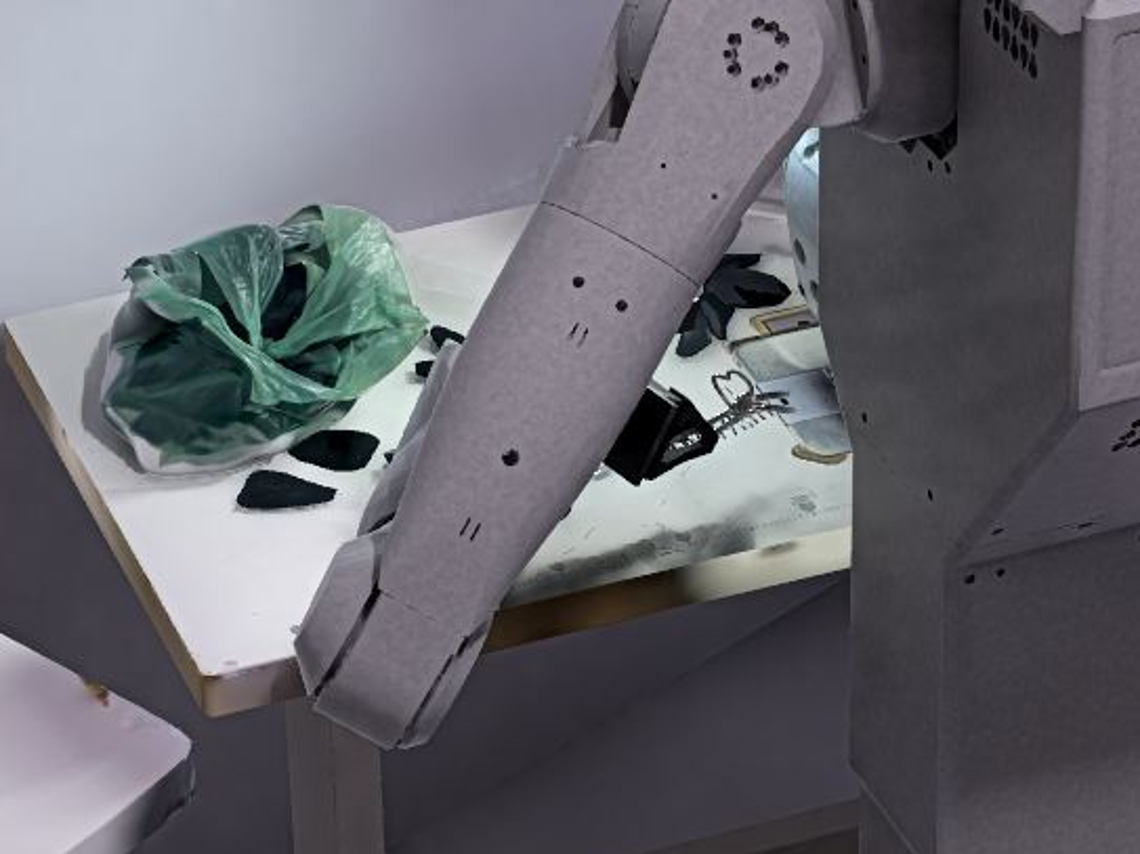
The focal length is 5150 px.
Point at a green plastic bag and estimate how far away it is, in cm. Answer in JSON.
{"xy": [349, 311], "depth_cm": 389.0}
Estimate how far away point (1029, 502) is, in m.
3.29
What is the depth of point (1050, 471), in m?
3.23
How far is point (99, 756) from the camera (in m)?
3.58
